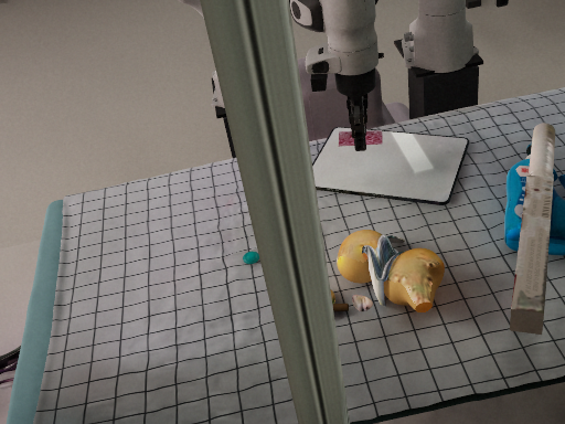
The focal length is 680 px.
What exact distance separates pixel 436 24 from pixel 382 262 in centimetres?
75.6

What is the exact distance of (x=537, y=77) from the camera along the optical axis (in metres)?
2.811

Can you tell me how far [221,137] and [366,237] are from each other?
5.805 ft

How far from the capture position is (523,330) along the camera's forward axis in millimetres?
947

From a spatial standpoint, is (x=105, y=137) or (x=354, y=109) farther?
(x=105, y=137)

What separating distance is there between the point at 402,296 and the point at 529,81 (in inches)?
80.71

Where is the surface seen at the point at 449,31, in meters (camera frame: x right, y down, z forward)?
(0.397, -0.428, 1.617)

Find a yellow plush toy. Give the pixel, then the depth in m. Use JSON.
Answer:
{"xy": [416, 285], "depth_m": 1.034}

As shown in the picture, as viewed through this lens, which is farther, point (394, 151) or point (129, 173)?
point (129, 173)

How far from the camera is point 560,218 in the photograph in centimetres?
112.3

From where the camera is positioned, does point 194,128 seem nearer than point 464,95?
No

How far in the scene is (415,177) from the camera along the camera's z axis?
4.450ft

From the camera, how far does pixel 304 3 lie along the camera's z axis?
1184mm

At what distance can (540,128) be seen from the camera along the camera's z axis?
4.160ft

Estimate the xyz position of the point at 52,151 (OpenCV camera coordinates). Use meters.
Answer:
(-0.990, -0.259, 2.930)

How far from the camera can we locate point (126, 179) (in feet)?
8.792

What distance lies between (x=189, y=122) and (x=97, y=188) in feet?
1.720

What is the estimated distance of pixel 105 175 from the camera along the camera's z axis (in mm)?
2727
